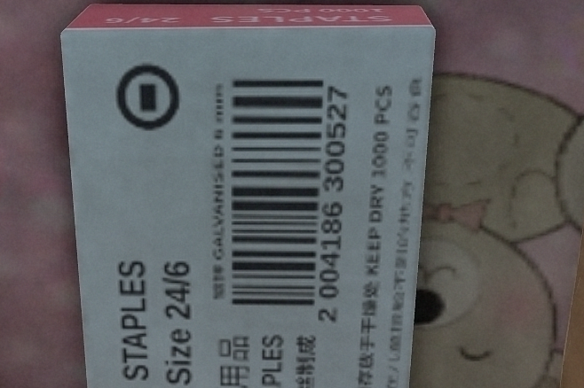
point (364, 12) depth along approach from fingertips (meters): 0.033
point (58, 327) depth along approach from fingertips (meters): 0.042
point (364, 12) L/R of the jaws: right
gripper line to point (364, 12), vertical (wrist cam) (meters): up by 0.015
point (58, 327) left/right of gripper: left
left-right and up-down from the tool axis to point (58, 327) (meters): left by 0.024 / down by 0.030
